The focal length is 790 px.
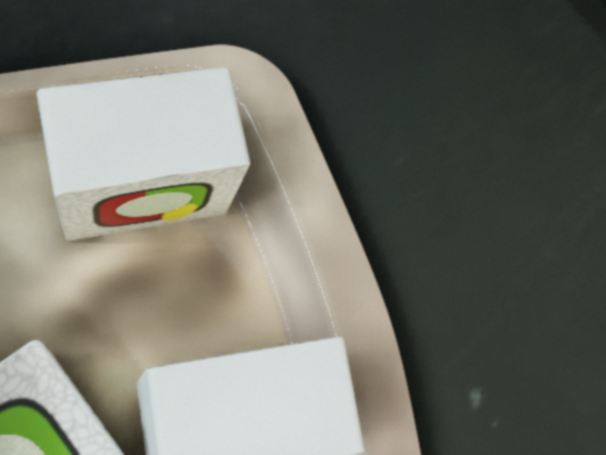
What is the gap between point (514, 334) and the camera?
19.8cm

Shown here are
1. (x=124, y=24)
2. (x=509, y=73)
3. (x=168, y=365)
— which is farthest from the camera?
(x=509, y=73)

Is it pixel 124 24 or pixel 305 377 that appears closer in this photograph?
pixel 305 377

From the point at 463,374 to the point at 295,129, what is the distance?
0.072 meters

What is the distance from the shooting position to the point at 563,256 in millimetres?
207

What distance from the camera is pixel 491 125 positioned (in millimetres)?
212

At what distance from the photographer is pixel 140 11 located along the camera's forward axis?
197 mm

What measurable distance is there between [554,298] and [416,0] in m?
0.088

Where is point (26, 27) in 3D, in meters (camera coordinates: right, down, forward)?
(-0.066, -0.048, 0.189)

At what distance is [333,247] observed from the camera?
0.590 feet

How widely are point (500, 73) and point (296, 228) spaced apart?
7.9 centimetres

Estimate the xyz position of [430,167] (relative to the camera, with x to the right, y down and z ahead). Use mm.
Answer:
(33, -15, 204)

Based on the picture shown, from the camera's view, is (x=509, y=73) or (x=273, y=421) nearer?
(x=273, y=421)

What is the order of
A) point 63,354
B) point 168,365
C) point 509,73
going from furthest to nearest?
point 509,73 > point 63,354 > point 168,365

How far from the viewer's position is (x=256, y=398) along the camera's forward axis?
140 mm

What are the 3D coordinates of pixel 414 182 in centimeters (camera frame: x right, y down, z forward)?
(2.8, -1.1, 20.2)

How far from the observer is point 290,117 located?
0.186 m

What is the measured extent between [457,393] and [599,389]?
3.8cm

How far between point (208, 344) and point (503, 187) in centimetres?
8.8

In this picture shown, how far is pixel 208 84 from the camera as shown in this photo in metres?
0.153

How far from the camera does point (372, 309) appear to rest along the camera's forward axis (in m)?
0.178

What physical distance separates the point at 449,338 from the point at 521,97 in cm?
7.0

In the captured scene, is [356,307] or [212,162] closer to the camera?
[212,162]
